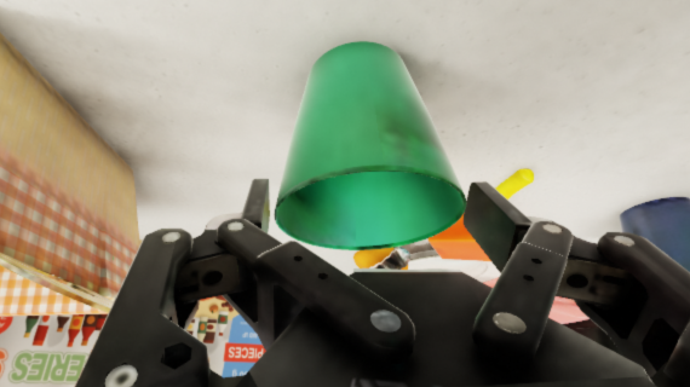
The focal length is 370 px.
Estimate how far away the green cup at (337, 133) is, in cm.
18.4
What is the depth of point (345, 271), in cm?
50.1
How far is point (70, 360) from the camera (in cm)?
32.5
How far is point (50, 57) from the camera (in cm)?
18.5
